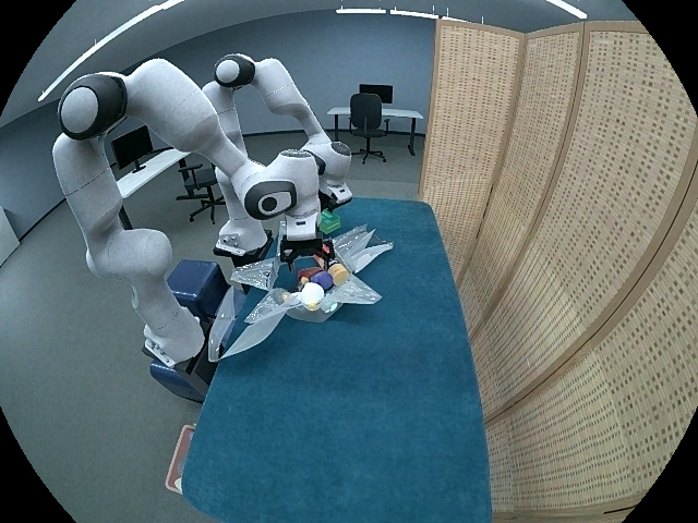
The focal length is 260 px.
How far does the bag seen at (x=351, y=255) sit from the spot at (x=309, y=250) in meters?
That's roughly 0.242 meters.
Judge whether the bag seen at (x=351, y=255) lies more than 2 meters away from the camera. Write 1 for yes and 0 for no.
0
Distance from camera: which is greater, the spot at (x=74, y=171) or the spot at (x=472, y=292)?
That would be the spot at (x=472, y=292).
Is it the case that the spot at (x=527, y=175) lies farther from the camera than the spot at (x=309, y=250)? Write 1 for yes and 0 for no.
1
